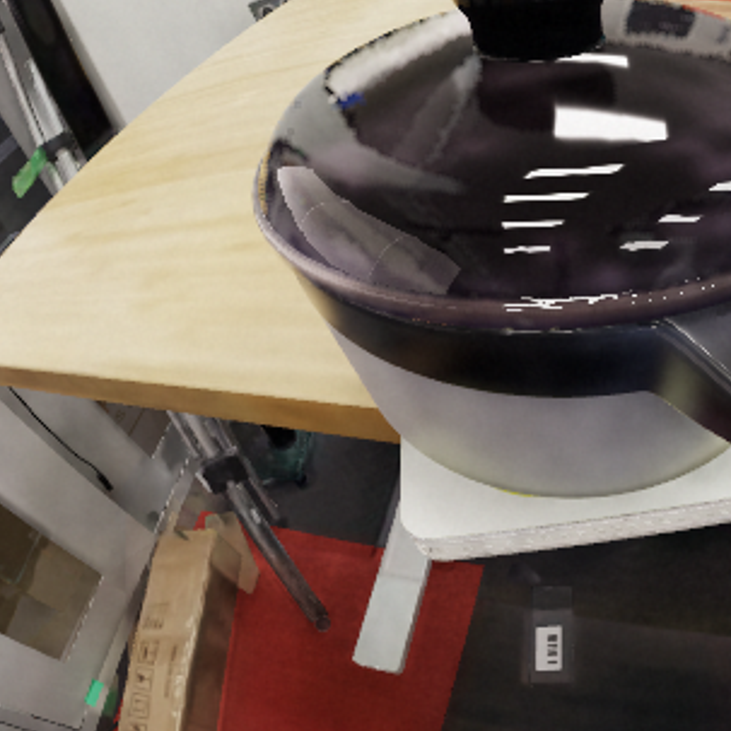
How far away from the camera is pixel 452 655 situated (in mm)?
833

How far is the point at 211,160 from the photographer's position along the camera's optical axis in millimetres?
331

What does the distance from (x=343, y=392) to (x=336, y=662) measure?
2.803 feet

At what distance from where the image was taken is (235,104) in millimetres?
392

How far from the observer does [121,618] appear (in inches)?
39.36

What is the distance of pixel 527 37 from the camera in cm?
8.9

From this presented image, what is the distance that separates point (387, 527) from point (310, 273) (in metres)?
0.984

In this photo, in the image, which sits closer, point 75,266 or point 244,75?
point 75,266

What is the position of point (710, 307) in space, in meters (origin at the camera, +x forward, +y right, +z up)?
(0.069, 0.046, 0.009)

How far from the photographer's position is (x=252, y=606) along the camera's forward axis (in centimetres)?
99.4

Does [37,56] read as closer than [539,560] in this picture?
Yes

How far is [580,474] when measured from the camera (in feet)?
0.342

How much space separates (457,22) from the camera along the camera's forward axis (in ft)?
0.400

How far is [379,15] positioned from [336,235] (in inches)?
18.59

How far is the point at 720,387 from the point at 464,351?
36 mm

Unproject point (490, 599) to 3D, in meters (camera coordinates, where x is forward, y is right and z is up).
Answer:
(0.877, 0.200, -0.378)

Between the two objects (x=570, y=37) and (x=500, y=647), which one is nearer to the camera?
(x=570, y=37)
